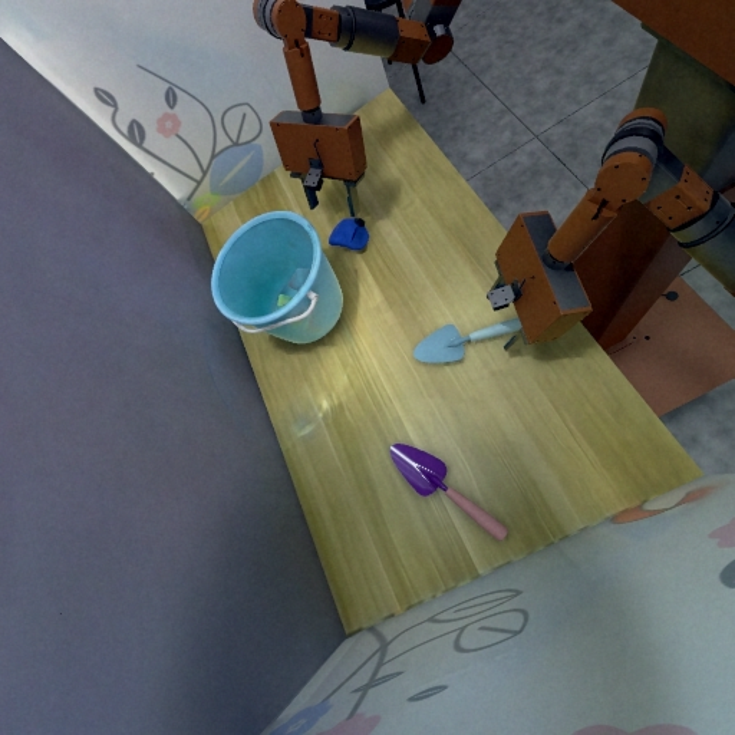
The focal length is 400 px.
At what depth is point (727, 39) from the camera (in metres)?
0.332

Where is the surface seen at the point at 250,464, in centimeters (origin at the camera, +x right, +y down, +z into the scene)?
(-18.9, 15.7, 63.9)

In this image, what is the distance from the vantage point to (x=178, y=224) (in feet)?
2.896

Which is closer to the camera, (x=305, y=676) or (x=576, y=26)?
(x=305, y=676)

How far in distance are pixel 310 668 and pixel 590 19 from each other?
248.1 centimetres

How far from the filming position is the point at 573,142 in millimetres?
1575

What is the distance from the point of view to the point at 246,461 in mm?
632

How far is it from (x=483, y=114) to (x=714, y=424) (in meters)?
1.504

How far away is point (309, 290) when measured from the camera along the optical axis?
25.48 inches

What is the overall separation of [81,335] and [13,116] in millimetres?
363

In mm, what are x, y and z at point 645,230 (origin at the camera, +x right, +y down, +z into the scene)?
(400, -197, 569)

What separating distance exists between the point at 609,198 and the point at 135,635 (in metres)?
0.602

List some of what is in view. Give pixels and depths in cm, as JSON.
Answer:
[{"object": "light blue bucket", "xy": [250, 299], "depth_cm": 79.5}, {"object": "purple trowel", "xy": [425, 467], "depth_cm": 67.0}, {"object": "light blue hand trowel", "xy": [448, 335], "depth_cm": 72.0}]

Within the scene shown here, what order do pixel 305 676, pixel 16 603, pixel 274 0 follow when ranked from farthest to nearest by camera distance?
pixel 274 0
pixel 305 676
pixel 16 603

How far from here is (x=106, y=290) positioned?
0.538m

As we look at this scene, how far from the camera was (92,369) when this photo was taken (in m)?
0.444

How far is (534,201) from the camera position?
1.555 m

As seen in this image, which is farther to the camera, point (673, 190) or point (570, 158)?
point (570, 158)
